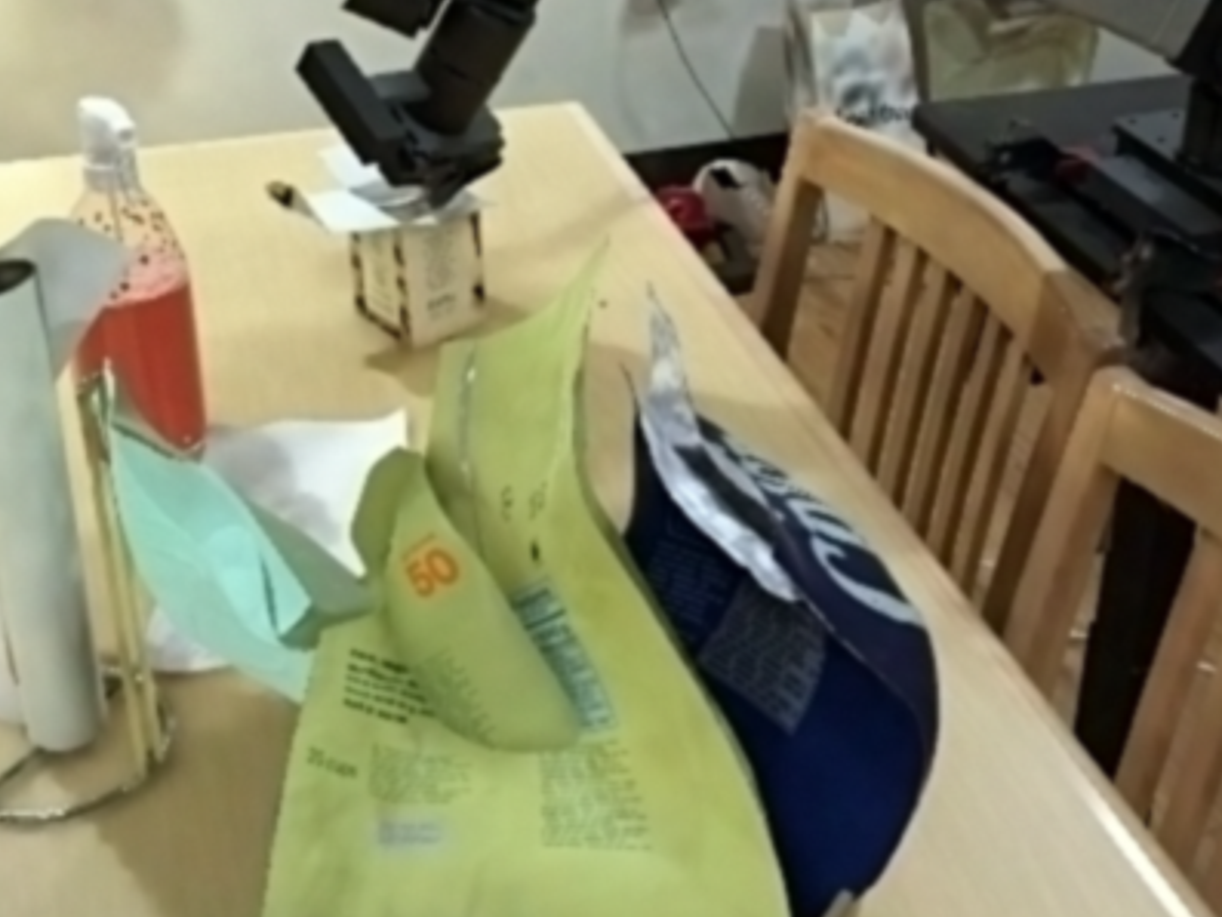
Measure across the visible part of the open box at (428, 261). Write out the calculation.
Real span ≈ 17.8 cm
Edge pixels: (337, 144), (478, 325)
Apparent span = √((478 − 337)² + (325 − 144)²) = 229 px
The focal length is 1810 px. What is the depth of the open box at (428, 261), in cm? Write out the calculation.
Depth = focal length × real span ÷ apparent span = 1810 × 17.8 ÷ 229 = 140.7 cm
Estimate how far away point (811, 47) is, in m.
3.170
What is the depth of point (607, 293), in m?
1.469
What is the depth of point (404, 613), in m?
0.849
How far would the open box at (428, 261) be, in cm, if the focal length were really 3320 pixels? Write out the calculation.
Depth = focal length × real span ÷ apparent span = 3320 × 17.8 ÷ 229 = 258.1 cm
